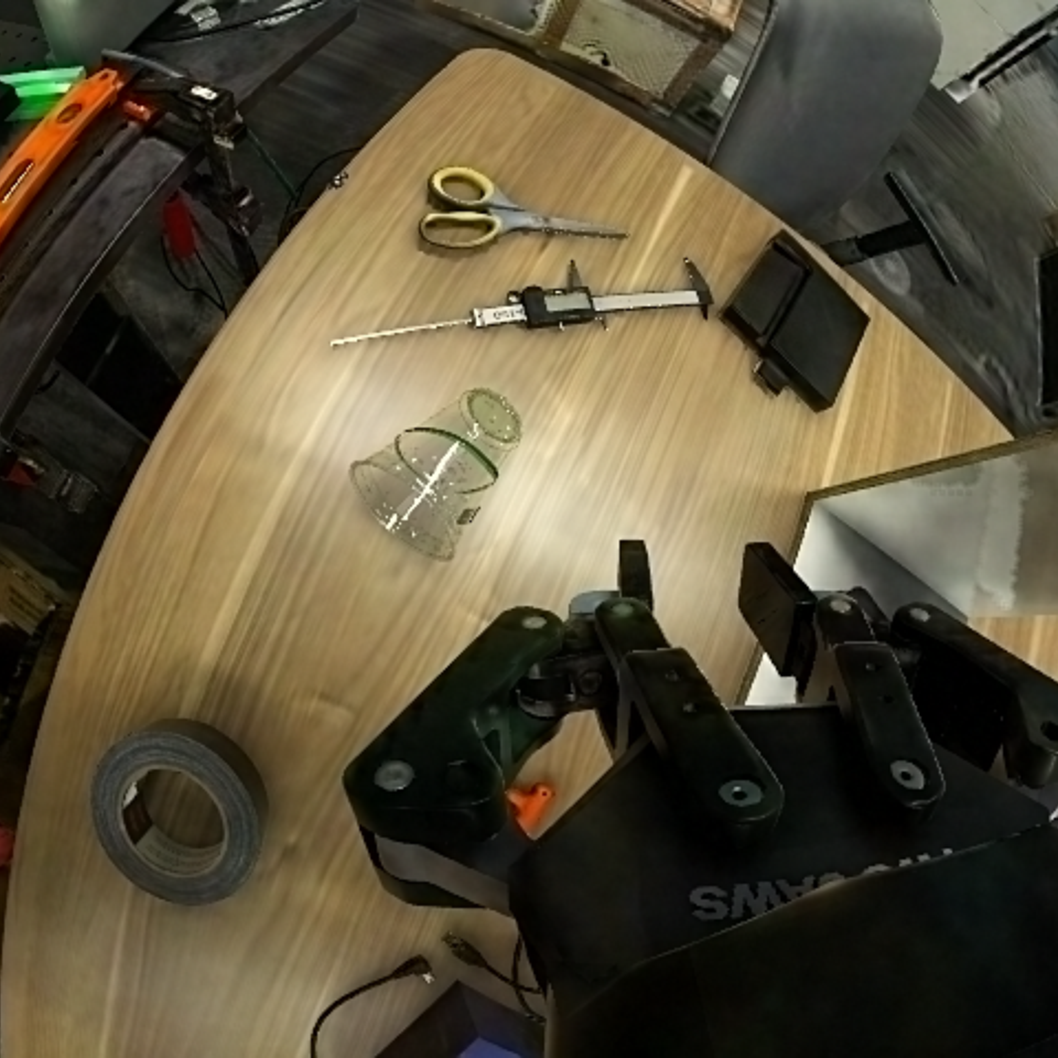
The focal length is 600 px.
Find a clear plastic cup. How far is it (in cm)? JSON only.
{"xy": [419, 466], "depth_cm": 35.6}
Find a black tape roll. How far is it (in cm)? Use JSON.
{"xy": [111, 821], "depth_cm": 27.8}
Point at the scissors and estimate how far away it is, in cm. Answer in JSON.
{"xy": [514, 221], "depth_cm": 47.5}
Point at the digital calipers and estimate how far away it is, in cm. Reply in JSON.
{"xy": [556, 303], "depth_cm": 47.8}
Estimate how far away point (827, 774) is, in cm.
8.1
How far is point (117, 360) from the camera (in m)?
0.466
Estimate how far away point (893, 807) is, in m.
0.068
